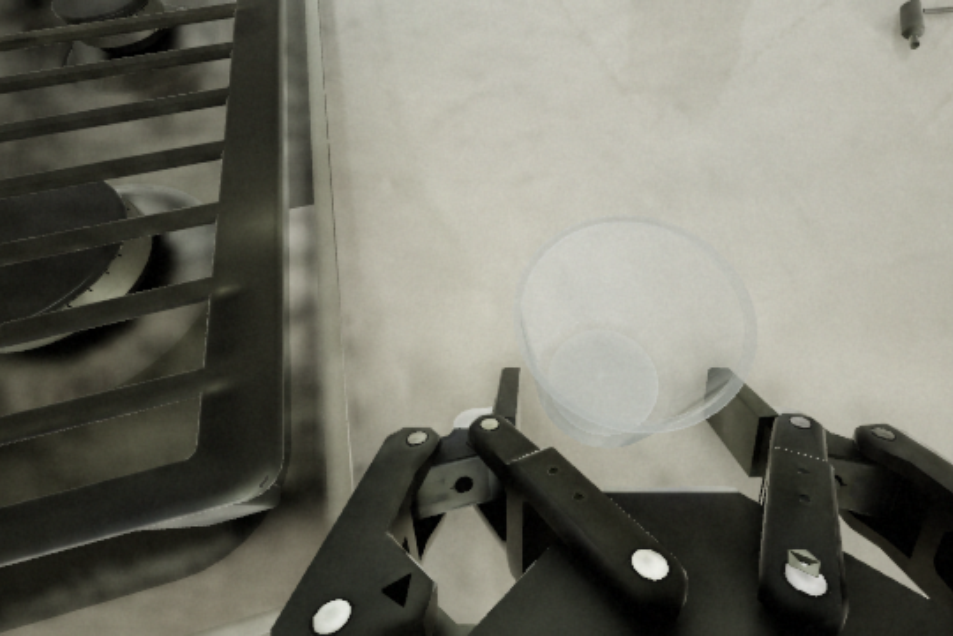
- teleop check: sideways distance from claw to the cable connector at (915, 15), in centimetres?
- Right 22.3 centimetres
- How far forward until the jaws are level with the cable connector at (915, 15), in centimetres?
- 17.5 centimetres
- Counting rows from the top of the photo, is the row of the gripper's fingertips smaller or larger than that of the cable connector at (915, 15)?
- Larger
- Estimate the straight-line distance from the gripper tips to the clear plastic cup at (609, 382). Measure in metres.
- 0.007 metres
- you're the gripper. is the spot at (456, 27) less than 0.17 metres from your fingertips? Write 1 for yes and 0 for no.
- 0
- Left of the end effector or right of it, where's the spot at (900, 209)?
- Right
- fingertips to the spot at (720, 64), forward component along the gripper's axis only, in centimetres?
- 15.5 centimetres
